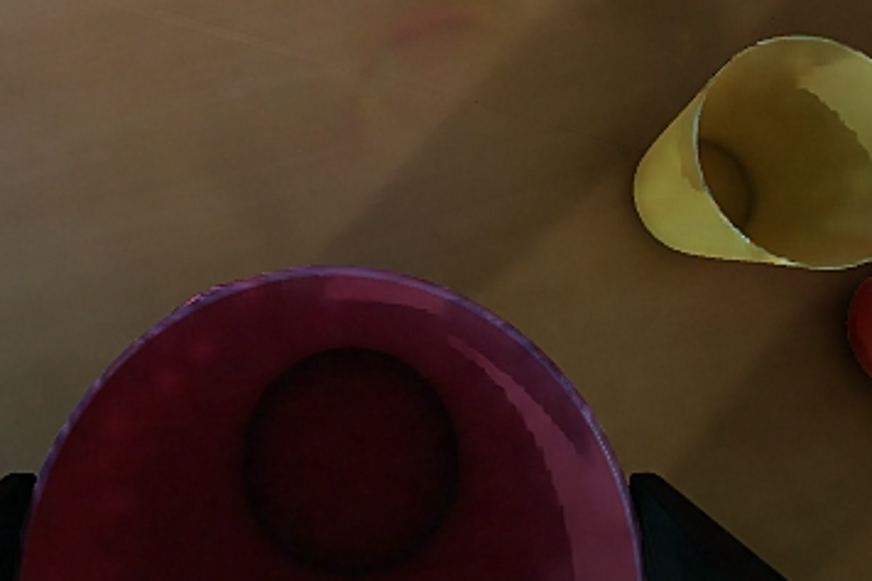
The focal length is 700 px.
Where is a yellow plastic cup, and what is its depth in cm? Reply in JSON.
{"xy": [802, 145], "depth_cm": 27.2}
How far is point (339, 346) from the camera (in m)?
0.166
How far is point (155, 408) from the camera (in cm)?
10.8
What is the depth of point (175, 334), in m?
0.094
